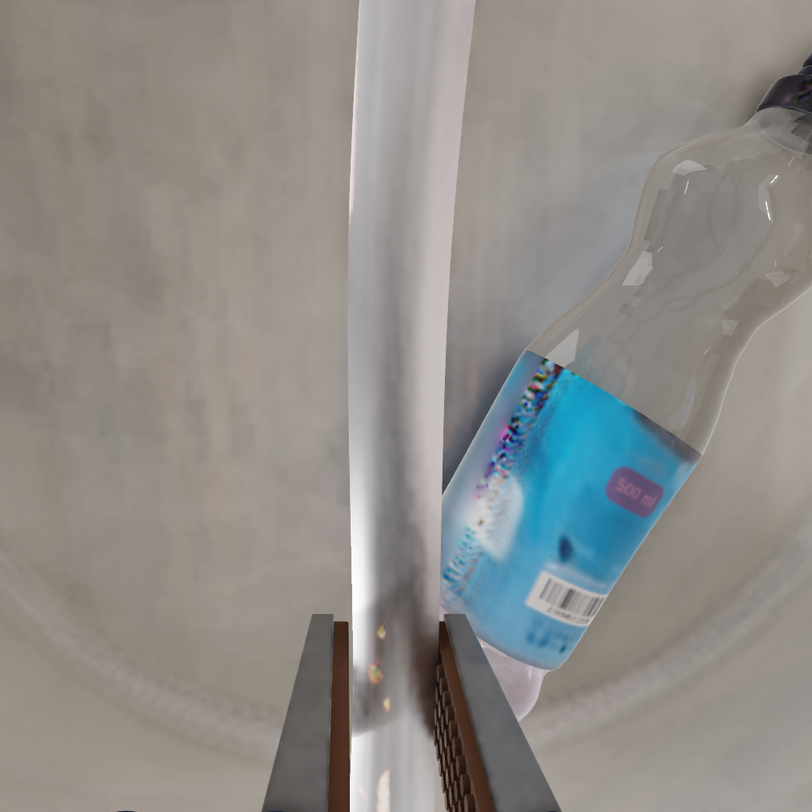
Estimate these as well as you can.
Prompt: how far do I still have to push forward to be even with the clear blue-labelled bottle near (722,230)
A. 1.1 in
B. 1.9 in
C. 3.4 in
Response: C.

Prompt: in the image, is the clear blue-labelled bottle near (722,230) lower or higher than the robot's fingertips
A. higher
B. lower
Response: A.

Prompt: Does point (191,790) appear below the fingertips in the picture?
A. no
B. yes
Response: B.

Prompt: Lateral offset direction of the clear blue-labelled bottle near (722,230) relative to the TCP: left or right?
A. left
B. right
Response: B.

